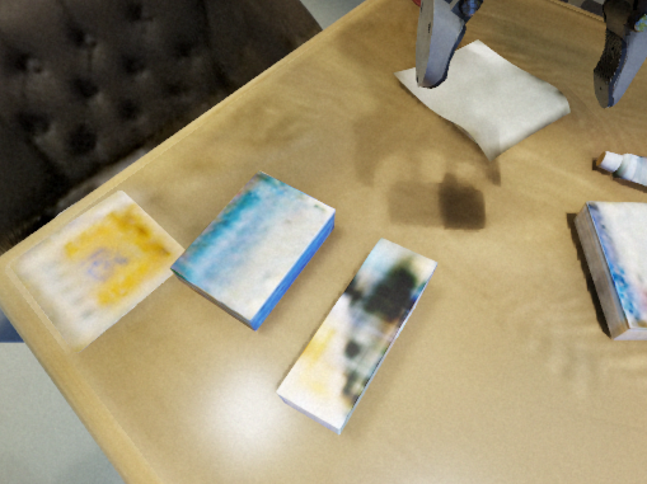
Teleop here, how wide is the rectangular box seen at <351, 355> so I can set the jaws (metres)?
roughly 0.04m
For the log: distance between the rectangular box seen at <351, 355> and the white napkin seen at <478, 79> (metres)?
roughly 0.32m
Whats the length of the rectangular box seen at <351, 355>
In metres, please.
roughly 0.12m
